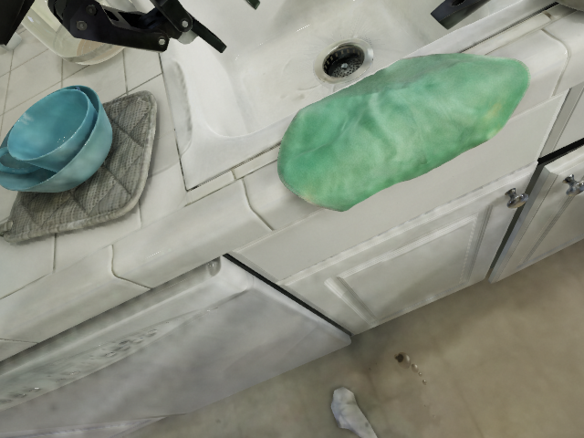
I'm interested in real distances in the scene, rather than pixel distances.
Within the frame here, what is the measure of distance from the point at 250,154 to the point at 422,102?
173 mm

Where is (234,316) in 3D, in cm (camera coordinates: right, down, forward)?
(-8.7, 14.8, 54.7)

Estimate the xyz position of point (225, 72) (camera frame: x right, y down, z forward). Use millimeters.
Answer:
(-130, -291, 714)

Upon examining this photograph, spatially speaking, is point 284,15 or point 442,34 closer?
point 442,34

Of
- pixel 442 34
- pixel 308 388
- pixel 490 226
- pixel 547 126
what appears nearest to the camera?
pixel 547 126

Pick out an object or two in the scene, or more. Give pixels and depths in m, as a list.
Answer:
- green cloth [359,122]: 0.308 m
- crumpled tissue [346,412]: 1.037 m
- grey quilted pot holder [72,206]: 0.415 m
- teal cup [42,143]: 0.446 m
- blue bowl [102,130]: 0.409 m
- dishwasher door [136,373]: 0.632 m

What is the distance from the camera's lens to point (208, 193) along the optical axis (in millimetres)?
368

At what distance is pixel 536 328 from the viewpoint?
965 millimetres

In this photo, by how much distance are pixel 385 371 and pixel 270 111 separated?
0.84 metres

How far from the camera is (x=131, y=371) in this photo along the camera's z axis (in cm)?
61.6

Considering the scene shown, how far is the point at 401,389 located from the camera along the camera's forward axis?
102.7 cm

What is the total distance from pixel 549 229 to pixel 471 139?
21.51 inches

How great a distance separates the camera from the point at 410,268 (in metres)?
0.67

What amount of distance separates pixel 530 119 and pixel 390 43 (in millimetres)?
348

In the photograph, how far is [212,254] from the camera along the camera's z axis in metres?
0.39

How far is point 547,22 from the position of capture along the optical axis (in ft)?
1.02

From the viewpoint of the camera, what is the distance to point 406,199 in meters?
0.44

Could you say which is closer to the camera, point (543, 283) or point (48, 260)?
point (48, 260)
